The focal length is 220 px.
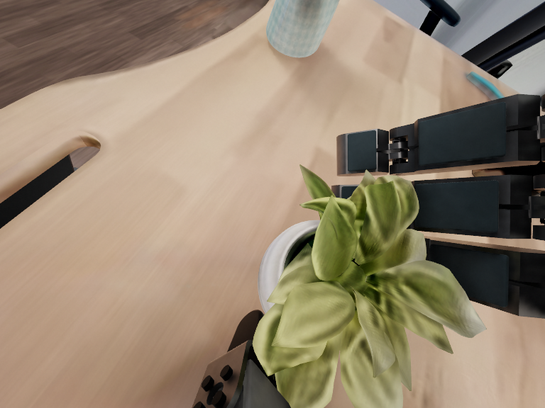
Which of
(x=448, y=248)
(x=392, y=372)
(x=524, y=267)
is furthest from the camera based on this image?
(x=448, y=248)

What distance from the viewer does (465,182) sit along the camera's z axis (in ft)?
0.32

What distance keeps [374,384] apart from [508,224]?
0.273 ft

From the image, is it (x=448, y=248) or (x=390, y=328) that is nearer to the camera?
(x=390, y=328)

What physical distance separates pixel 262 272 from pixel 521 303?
4.36 inches

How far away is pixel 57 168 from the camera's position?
0.49 meters

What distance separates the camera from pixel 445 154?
0.329 feet

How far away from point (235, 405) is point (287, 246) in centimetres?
6.2

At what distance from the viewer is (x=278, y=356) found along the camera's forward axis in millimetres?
76

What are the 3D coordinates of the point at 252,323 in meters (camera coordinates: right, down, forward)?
(-0.009, 0.055, 0.098)

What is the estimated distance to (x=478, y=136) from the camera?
0.09 metres

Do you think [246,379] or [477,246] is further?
[477,246]

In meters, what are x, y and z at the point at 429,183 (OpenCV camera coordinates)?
(0.079, -0.011, 0.108)

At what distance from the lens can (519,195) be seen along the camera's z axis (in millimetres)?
89

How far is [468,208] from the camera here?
0.314ft

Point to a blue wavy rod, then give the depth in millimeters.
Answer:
(493, 95), 443 millimeters

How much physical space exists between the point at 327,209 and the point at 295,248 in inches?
1.52

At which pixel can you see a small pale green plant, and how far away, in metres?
(336, 273), 0.088 metres

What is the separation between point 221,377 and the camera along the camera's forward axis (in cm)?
7.2
